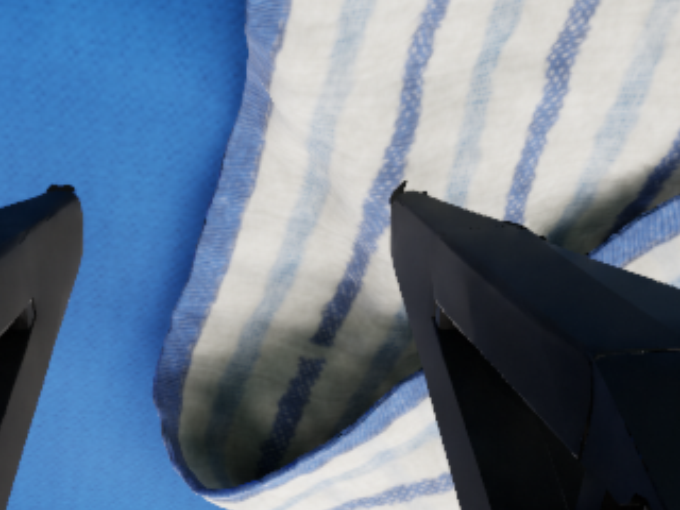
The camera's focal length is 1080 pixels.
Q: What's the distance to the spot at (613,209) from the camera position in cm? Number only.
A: 19.5
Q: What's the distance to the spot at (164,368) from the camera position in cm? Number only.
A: 20.7
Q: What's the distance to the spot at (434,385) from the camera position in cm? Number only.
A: 14.8
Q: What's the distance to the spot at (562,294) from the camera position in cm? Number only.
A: 11.2
